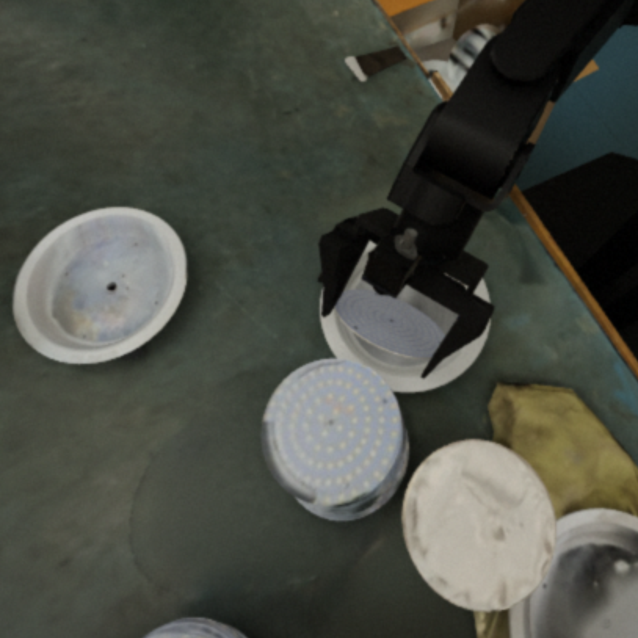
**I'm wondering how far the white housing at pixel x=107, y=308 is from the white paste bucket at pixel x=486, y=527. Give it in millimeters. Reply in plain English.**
Estimated: 410 millimetres.

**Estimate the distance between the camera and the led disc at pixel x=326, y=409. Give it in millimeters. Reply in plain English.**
The camera is 407 millimetres from the led disc at pixel x=326, y=409.

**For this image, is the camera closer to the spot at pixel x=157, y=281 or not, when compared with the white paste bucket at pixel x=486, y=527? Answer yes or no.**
no

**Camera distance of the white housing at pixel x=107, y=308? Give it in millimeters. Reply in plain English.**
Roughly 537 millimetres from the viewpoint.

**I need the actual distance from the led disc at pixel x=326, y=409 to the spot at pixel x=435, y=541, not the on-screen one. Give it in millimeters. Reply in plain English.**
Just about 122 millimetres.

